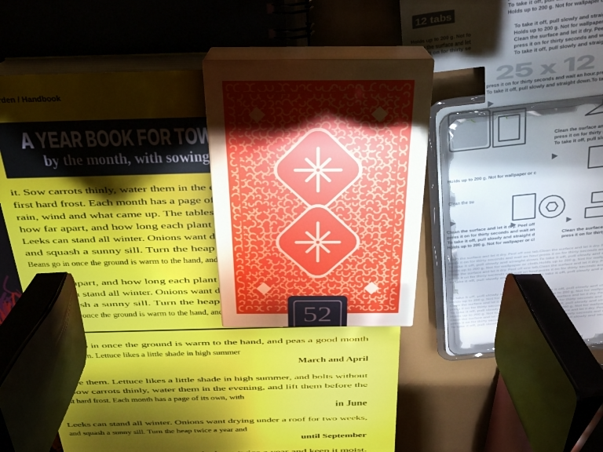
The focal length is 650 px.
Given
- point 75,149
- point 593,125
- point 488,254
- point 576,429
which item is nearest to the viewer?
point 576,429

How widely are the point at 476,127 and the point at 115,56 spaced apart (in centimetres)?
13.2

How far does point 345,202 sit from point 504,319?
0.081 metres

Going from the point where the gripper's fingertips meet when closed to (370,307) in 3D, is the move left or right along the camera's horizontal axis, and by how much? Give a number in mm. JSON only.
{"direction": "right", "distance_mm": 26}

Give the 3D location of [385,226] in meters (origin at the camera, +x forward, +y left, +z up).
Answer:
(0.207, -0.027, 0.000)

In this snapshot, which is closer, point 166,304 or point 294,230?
point 294,230

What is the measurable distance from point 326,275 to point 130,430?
0.389 feet

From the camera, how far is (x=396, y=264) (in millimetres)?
213

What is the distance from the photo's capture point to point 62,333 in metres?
0.120

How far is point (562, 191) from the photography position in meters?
0.248

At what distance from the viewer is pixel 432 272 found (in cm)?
28.8

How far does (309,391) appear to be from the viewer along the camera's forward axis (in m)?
0.261

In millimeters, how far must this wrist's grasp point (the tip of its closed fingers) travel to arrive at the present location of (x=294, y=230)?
62

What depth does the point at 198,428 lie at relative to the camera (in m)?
0.270

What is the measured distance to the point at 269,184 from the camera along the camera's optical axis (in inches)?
7.90

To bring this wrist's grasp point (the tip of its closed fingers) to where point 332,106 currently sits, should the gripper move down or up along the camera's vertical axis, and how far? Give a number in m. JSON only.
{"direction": "up", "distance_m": 0.047}

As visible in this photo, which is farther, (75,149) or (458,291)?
(458,291)

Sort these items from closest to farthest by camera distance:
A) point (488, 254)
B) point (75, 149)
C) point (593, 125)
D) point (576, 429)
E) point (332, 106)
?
point (576, 429), point (332, 106), point (75, 149), point (593, 125), point (488, 254)

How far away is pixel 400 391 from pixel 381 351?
75mm

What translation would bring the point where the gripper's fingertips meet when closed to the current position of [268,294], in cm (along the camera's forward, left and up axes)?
(7.2, 0.9, -1.1)

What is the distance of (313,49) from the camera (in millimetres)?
197

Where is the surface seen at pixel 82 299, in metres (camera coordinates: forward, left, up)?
(0.242, 0.081, -0.027)

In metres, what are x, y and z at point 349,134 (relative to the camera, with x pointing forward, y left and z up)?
(0.193, -0.014, 0.027)

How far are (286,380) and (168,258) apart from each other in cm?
7.0

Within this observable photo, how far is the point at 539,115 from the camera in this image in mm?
235

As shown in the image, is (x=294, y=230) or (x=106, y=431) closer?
(x=294, y=230)
